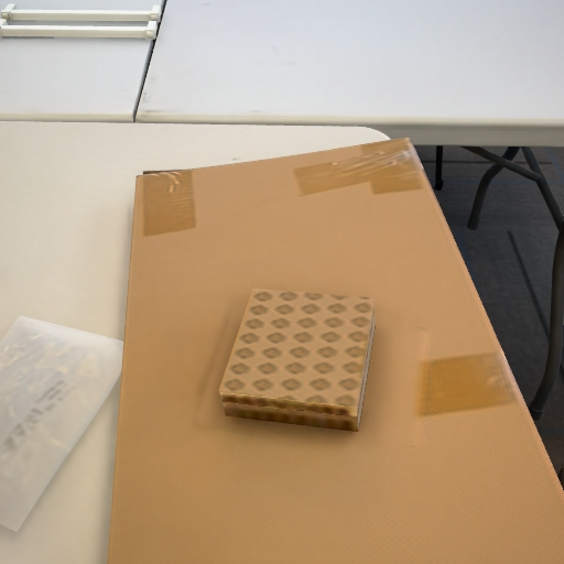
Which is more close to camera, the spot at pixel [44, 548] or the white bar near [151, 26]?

the spot at pixel [44, 548]

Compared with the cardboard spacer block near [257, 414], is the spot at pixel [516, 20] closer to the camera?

nope

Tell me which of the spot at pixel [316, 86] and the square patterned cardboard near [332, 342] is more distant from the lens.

the spot at pixel [316, 86]

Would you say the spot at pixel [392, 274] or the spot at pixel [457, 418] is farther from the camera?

the spot at pixel [392, 274]

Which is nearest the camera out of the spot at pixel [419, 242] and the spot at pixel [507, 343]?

the spot at pixel [419, 242]

